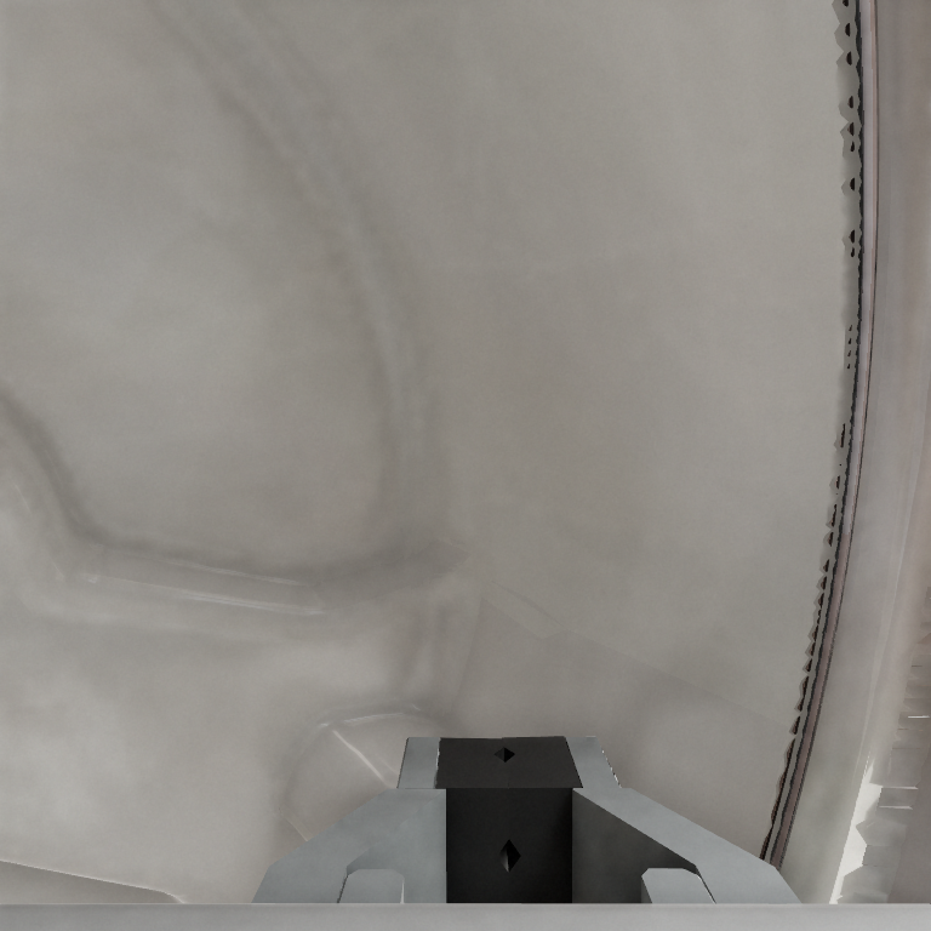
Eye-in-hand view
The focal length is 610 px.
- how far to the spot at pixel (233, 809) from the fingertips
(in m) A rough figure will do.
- 0.05 meters.
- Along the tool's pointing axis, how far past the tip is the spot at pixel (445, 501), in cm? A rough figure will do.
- 4 centimeters.
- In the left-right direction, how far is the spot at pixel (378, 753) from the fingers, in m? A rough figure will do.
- Left: 0.02 meters.
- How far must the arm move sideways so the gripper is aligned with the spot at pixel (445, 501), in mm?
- Left: 10 millimeters.
